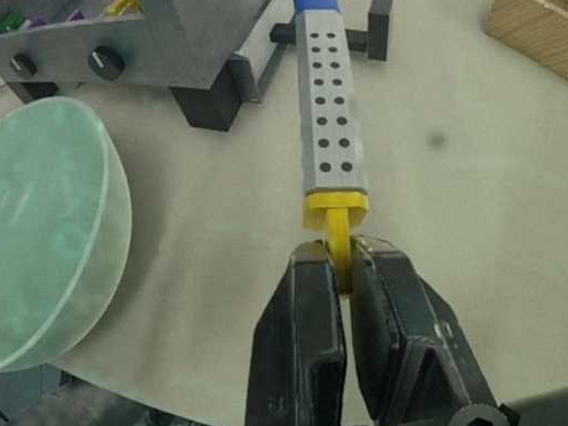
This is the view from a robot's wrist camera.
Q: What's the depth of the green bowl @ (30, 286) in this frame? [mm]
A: 167 millimeters
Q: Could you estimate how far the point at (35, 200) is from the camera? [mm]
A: 182 millimeters
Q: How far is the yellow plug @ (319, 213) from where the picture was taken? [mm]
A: 95 millimeters
